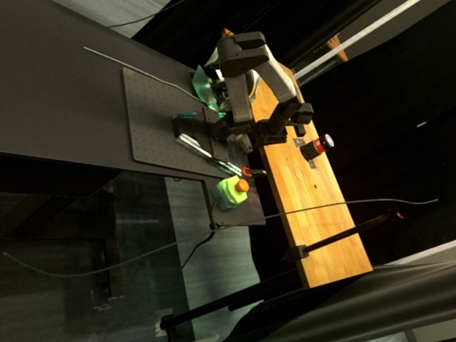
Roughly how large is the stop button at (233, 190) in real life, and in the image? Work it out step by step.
Actual span: about 9.1 cm
Endpoints: (220, 198), (247, 183)
Span in pixels = sqrt((247 - 220)^2 + (198 - 183)^2) = 31 px
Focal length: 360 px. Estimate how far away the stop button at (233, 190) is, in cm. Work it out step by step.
Depth = focal length * actual span / span in pixels = 360 * 9.1 / 31 = 105.7 cm
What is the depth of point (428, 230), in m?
1.818
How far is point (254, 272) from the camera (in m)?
2.377
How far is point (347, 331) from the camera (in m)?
1.172
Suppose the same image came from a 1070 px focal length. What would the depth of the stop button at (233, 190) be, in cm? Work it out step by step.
Depth = focal length * actual span / span in pixels = 1070 * 9.1 / 31 = 314.1 cm
